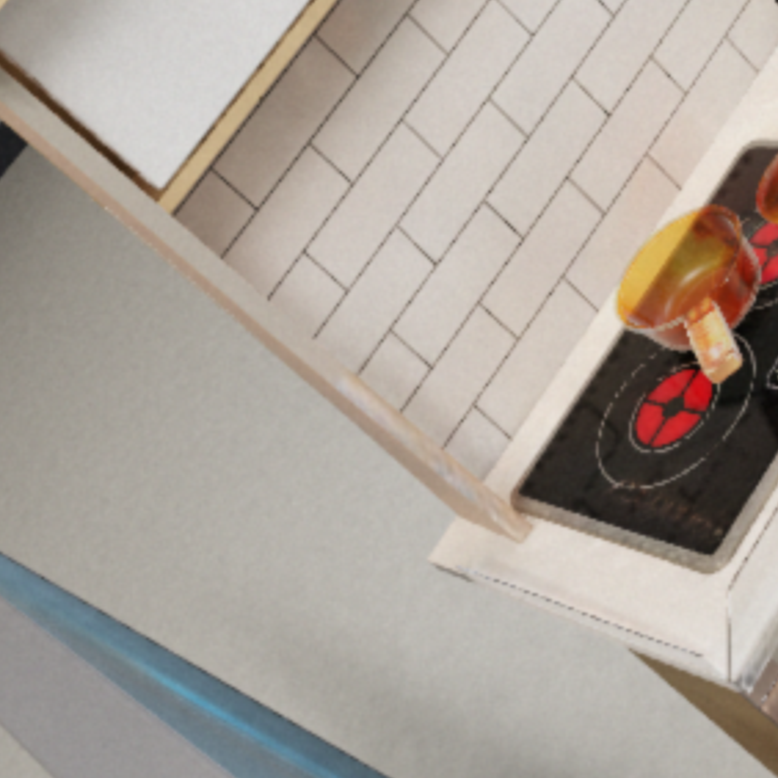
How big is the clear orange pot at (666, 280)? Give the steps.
Physical span: about 8.0 cm
Edges: (665, 344), (740, 223)
Span in the image = sqrt((740 - 665)^2 + (344 - 223)^2) = 142 px
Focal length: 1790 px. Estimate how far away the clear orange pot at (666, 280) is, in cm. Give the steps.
Depth = focal length * physical span / span in the image = 1790 * 8.0 / 142 = 100.8 cm
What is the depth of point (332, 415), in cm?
273.0
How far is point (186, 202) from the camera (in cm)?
98.4
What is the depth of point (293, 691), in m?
2.301
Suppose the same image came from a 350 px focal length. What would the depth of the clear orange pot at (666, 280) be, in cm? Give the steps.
Depth = focal length * physical span / span in the image = 350 * 8.0 / 142 = 19.7 cm
